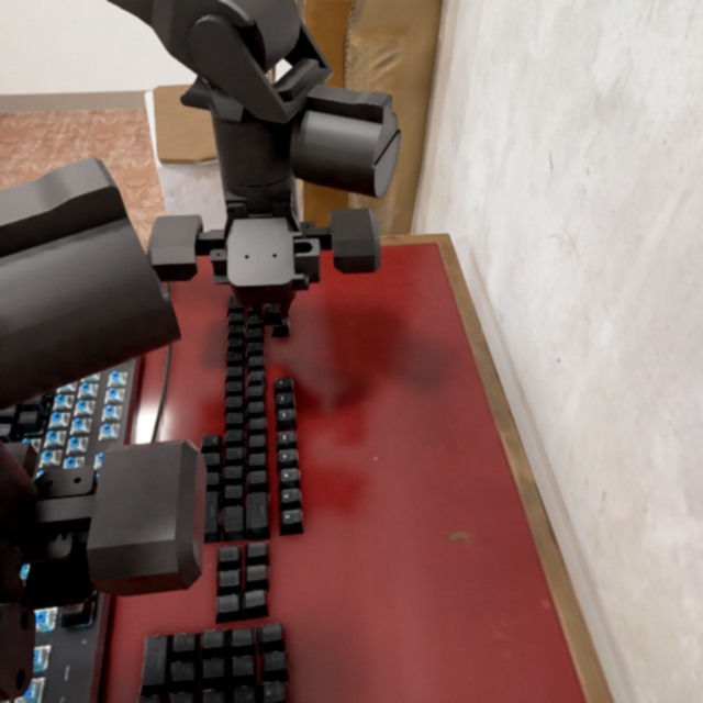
the keycap at (243, 668) camera range: 16 inches
farthest of pixel (394, 335) and pixel (224, 186): Pixel (394, 335)
pixel (169, 42) camera range: 15 inches
